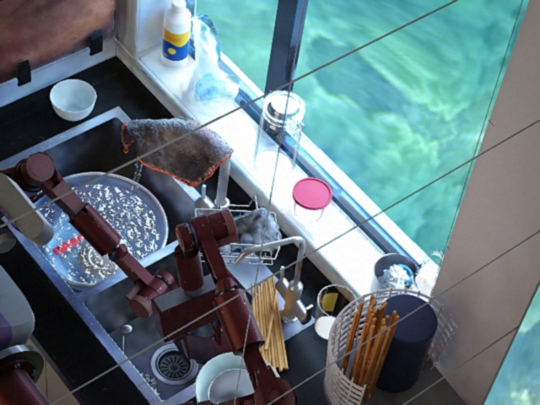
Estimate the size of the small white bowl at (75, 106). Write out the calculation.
Real span ≈ 10.9 cm
Opposite edges: (50, 100), (95, 100)
Span in pixels = 95 - 50 = 45 px
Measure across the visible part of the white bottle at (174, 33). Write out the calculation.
Real span ≈ 6.5 cm
Opposite edges: (162, 33), (189, 35)
Span in pixels = sqrt((189 - 162)^2 + (35 - 33)^2) = 27 px
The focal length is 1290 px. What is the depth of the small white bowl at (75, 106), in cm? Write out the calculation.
Depth = focal length * real span / span in pixels = 1290 * 10.9 / 45 = 312.5 cm
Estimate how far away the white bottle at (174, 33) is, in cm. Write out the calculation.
Depth = focal length * real span / span in pixels = 1290 * 6.5 / 27 = 310.6 cm
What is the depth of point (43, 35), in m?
2.95
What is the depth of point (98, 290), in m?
2.85
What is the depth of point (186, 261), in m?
2.36
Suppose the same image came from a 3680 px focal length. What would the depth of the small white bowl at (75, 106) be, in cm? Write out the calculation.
Depth = focal length * real span / span in pixels = 3680 * 10.9 / 45 = 891.4 cm
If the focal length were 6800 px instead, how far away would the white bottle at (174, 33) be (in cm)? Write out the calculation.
Depth = focal length * real span / span in pixels = 6800 * 6.5 / 27 = 1637.0 cm
